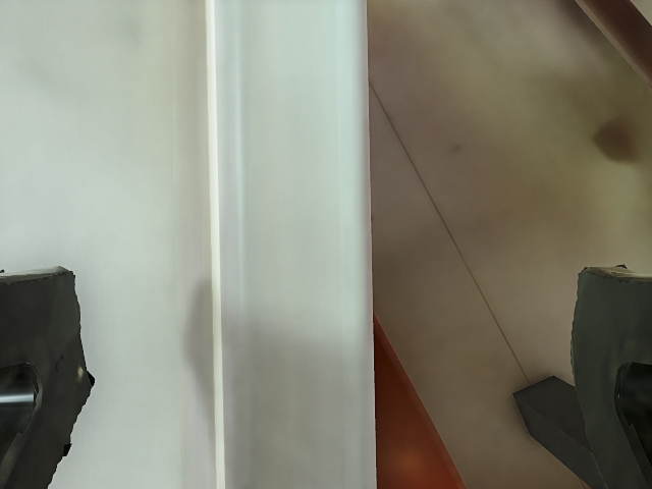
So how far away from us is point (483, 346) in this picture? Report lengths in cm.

The camera is 61.9 centimeters from point (483, 346).

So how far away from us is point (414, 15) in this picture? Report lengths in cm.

The camera is 61.1 centimeters from point (414, 15).

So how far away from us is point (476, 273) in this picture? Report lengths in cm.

The camera is 61.8 centimeters from point (476, 273).

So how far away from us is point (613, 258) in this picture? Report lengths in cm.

The camera is 62.2 centimeters from point (613, 258).

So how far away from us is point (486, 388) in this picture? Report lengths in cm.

The camera is 62.0 centimeters from point (486, 388).

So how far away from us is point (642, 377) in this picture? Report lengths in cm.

The camera is 6.5 centimeters from point (642, 377).

